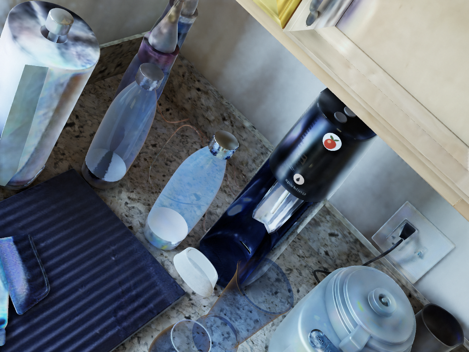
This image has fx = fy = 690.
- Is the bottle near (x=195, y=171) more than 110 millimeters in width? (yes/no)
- No
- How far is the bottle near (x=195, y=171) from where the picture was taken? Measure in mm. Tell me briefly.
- Approximately 1147 millimeters.
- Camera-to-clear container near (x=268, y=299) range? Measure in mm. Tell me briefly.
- I'd estimate 1159 millimeters.
